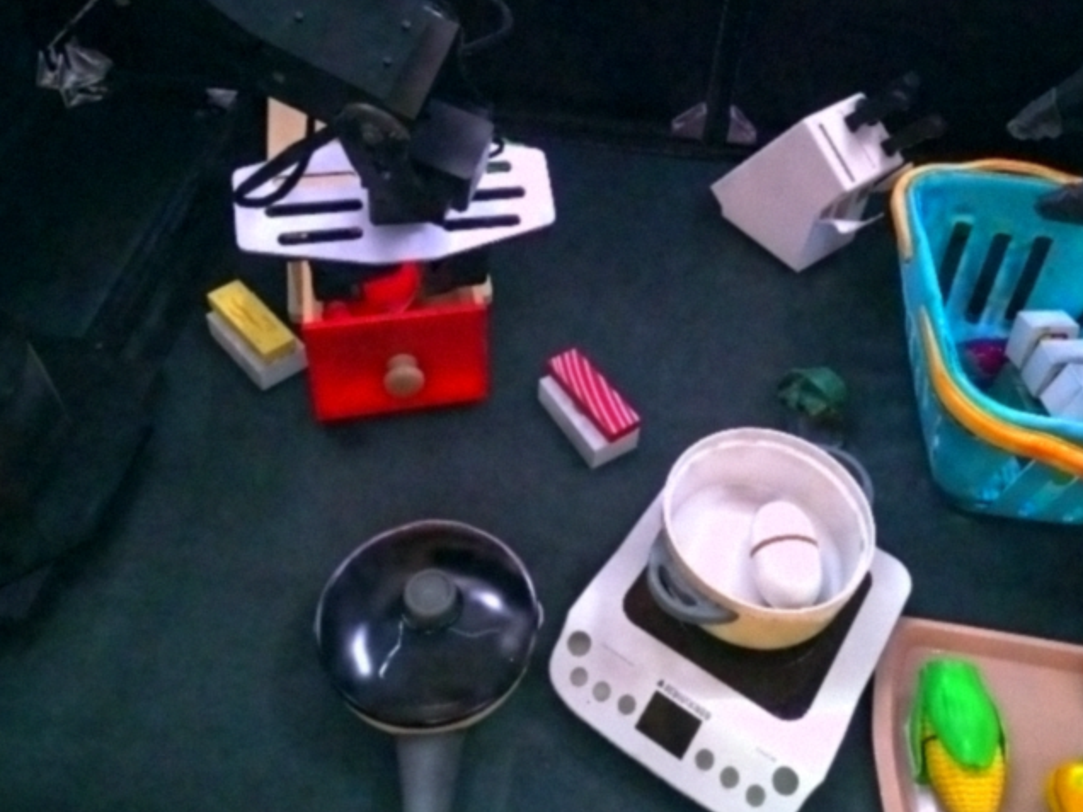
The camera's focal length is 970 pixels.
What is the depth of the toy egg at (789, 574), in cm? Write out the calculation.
Physical size ≈ 3.6 cm
Edges: (754, 574), (822, 574)
Apparent size = 822 − 754 = 68 px
Distance from the camera = focal length × physical size / apparent size = 970 × 3.6 / 68 = 51.4 cm
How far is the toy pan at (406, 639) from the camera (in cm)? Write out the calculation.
Physical size ≈ 11.8 cm
Edges: (315, 624), (538, 624)
Apparent size = 538 − 315 = 223 px
Distance from the camera = focal length × physical size / apparent size = 970 × 11.8 / 223 = 51.3 cm
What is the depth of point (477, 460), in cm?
64.4
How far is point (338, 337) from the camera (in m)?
0.593
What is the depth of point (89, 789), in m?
0.481
